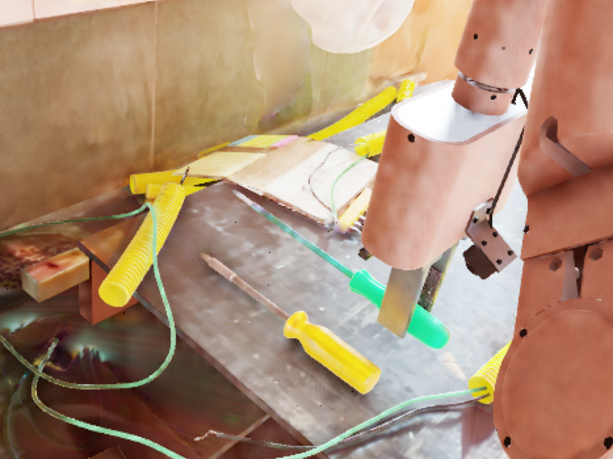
Which is nearest the camera out of the flat rectangular slab near <286, 180> and the short yellow conduit near <131, 277>? the short yellow conduit
Tell me the distance from the viewpoint to the yellow bit holder near <357, 207>. In cm, please. 70.4 cm
camera to the green screwdriver near <359, 285> distance pls
In cm, please. 55.5 cm
How far into the scene is the yellow handled screwdriver near <317, 335>, counting from the camera? In cm, please. 53.0 cm
I'd like to know the distance between the yellow bit holder near <357, 207> and point <331, 386>. In cm, please. 23.3 cm
Depth check: is point <428, 407> in front of point <248, 400> from the camera's point of view? yes
